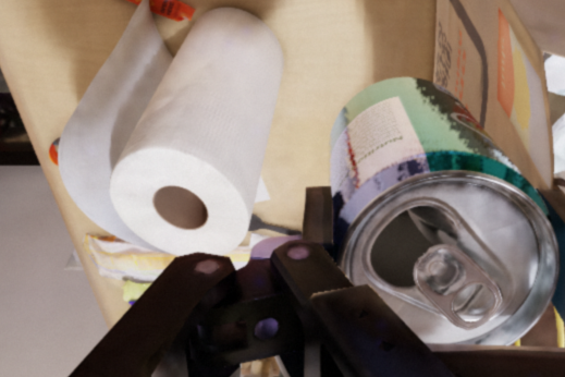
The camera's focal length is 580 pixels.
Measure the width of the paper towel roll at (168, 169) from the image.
approximately 15.8 cm
